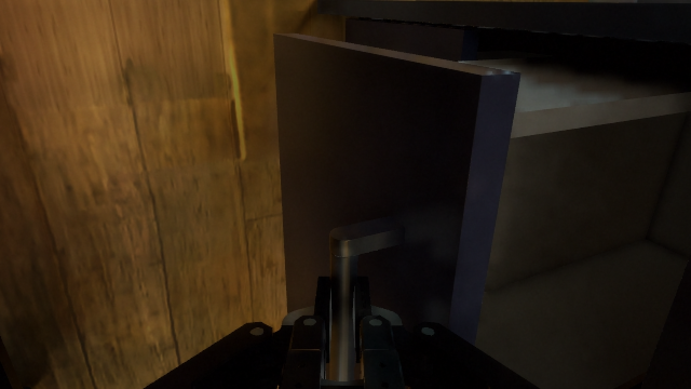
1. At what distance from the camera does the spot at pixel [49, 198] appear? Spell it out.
six hundred seven millimetres
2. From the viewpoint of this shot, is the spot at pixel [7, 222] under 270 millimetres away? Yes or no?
no
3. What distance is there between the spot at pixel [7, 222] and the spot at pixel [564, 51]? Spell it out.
six hundred ninety-four millimetres
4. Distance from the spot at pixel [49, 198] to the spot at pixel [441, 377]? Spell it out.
six hundred thirty-one millimetres
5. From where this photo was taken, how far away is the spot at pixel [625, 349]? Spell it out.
four hundred sixteen millimetres
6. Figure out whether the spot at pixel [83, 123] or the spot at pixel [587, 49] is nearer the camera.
the spot at pixel [587, 49]
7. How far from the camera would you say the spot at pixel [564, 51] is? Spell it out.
three hundred thirty-three millimetres
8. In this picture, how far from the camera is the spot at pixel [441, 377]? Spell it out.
one hundred sixty-six millimetres
